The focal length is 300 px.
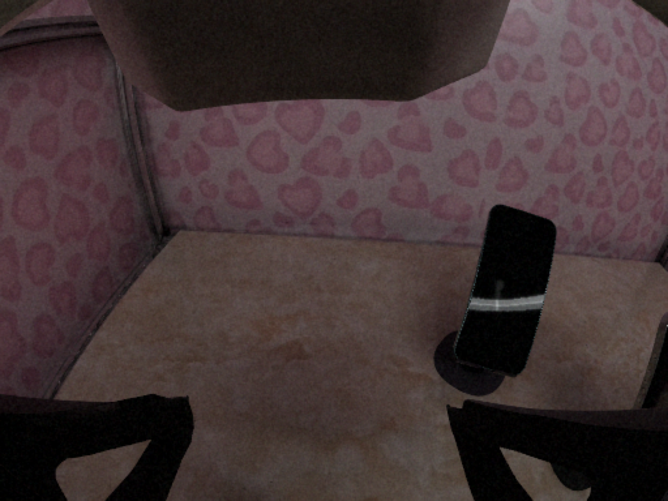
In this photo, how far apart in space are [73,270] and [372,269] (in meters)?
0.456

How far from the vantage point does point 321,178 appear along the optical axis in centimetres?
45.9

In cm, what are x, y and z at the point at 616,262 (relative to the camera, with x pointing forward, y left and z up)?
(42.4, -59.2, -2.6)

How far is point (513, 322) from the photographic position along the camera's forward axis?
0.727ft

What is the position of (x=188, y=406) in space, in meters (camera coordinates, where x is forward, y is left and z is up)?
(0.084, 0.050, -0.053)

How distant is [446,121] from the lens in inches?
15.33

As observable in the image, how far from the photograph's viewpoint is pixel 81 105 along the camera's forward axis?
0.962 feet

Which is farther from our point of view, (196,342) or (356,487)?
(196,342)

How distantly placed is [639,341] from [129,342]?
709 mm

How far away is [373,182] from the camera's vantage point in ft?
1.492

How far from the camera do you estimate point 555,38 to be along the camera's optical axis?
0.282 m

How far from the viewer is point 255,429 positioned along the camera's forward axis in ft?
0.732

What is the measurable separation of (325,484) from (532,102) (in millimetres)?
545

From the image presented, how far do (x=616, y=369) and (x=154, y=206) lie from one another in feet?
2.559

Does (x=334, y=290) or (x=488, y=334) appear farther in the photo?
(x=334, y=290)

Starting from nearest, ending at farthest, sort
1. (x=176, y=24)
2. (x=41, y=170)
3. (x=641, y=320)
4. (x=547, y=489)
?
(x=176, y=24) < (x=547, y=489) < (x=41, y=170) < (x=641, y=320)

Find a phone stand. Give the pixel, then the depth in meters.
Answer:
[485, 379], 0.261 meters

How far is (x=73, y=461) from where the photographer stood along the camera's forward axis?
0.155 meters
